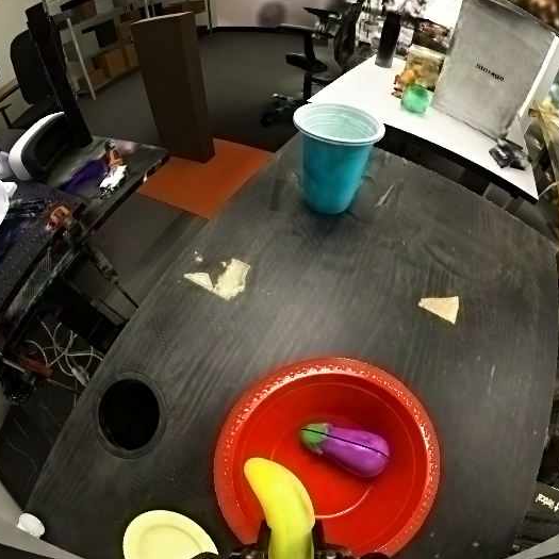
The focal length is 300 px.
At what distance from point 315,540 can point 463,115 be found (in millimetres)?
1047

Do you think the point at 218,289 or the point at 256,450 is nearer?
the point at 256,450

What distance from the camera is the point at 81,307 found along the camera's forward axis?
51.3cm

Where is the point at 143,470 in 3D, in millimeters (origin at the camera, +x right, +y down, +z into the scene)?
(-131, 172, 221)

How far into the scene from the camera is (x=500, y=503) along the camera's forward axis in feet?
0.615

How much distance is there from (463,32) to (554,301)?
0.761 m

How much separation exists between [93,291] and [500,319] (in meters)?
1.443

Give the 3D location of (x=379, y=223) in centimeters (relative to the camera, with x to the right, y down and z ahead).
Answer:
(12.9, -7.6, 37.6)

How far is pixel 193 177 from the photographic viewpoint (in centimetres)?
158.0

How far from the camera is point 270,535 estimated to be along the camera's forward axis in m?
0.120

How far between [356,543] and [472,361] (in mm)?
223

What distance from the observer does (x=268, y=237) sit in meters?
0.361

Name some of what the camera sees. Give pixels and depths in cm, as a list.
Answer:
- grey case (495,52): 51.3 cm
- headset (42,154): 44.2 cm
- yellow banana (293,500): 13.0 cm
- blue cup (325,171): 31.7 cm

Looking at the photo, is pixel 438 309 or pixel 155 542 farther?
pixel 438 309

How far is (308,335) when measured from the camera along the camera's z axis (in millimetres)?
294

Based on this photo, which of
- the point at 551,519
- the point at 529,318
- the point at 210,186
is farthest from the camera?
the point at 210,186

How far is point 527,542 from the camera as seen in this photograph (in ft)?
0.537

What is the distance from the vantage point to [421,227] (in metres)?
0.375
